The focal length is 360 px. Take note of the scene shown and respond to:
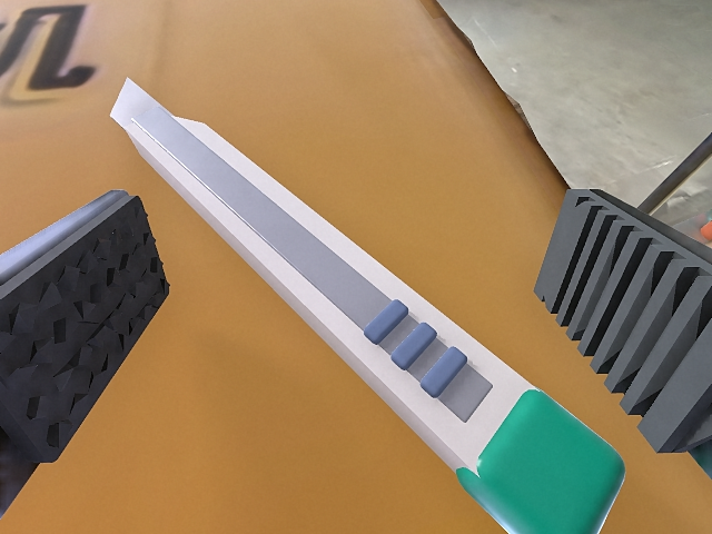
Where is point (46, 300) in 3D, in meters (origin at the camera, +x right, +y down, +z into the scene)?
(-0.038, 0.004, 0.045)

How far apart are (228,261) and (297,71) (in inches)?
3.46

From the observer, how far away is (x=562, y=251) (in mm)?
71

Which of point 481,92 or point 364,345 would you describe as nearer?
point 364,345

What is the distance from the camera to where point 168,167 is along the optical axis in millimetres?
94

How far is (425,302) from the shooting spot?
0.244 feet

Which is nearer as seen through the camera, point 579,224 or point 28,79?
point 579,224

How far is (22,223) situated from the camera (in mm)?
97

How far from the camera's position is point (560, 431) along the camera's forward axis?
2.39 inches

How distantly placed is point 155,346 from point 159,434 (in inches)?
0.73

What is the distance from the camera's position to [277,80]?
0.444ft

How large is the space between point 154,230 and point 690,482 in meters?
0.129

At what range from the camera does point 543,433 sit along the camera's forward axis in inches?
2.38

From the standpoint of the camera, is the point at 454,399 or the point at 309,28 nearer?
the point at 454,399

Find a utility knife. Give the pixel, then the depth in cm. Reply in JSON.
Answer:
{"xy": [429, 375], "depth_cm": 6.4}

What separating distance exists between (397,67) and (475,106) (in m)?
0.036

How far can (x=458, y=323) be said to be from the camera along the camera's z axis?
0.084m

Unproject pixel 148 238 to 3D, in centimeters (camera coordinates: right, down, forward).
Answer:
(-3.9, -0.5, 6.9)
